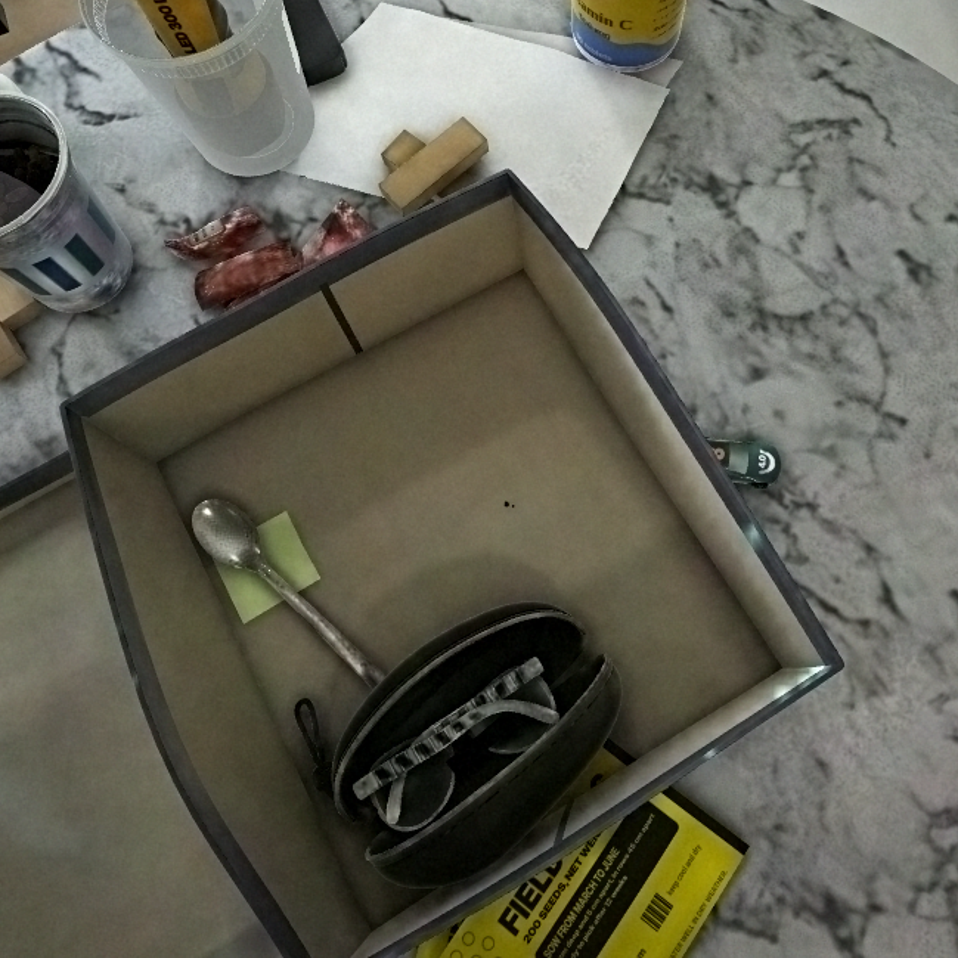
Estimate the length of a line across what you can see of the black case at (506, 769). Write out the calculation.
Actual span: about 15.1 cm
Opposite edges: (398, 885), (609, 659)
Span in the image = sqrt((609 - 398)^2 + (885 - 659)^2) = 309 px
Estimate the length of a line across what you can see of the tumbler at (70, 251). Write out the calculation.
Actual span: about 7.0 cm
Opposite edges: (25, 291), (112, 216)
Span in the image = sqrt((112 - 25)^2 + (291 - 216)^2) = 115 px
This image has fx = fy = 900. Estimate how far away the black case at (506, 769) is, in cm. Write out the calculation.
Depth = focal length * actual span / span in the image = 900 * 15.1 / 309 = 44.0 cm
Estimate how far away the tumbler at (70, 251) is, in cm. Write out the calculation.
Depth = focal length * actual span / span in the image = 900 * 7.0 / 115 = 54.8 cm
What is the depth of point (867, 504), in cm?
55.3
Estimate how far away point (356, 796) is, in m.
0.49
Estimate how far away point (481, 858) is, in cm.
43.3
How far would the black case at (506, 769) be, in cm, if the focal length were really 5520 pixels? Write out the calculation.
Depth = focal length * actual span / span in the image = 5520 * 15.1 / 309 = 269.7 cm
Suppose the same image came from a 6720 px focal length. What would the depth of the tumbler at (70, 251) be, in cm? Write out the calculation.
Depth = focal length * actual span / span in the image = 6720 * 7.0 / 115 = 409.0 cm
